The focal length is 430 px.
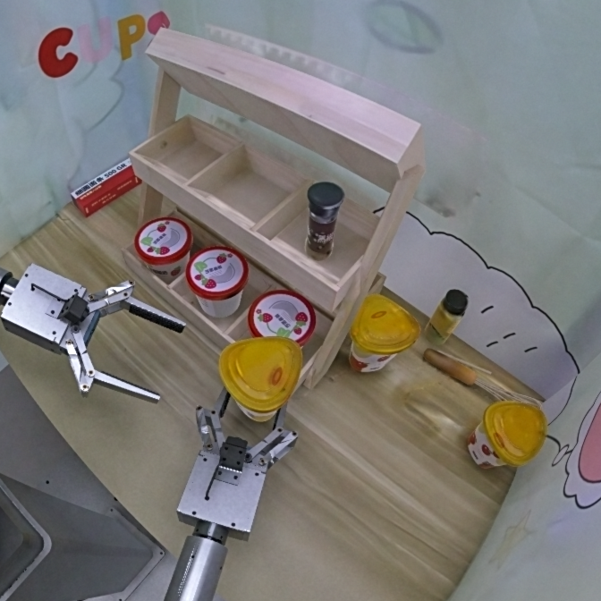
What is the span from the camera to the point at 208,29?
0.628 m

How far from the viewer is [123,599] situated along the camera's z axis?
2.440ft

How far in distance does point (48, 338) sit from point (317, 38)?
538 mm

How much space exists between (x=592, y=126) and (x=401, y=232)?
1.198 ft

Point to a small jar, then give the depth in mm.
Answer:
[435, 334], 705 mm

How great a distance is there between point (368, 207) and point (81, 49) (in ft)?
1.985

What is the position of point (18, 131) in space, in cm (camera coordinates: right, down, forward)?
(-50.5, -30.1, 60.2)

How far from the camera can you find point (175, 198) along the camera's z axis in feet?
1.960

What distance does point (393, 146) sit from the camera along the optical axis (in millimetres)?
388

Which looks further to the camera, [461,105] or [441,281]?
[441,281]

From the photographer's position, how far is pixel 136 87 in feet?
2.568

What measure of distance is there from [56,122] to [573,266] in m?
0.907

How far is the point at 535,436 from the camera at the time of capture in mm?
524

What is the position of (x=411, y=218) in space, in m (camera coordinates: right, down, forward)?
(0.176, -0.127, 0.644)

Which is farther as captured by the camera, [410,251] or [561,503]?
[410,251]

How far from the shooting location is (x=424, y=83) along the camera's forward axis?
491 mm

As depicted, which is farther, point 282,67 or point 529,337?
point 529,337

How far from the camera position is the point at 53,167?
0.755 m
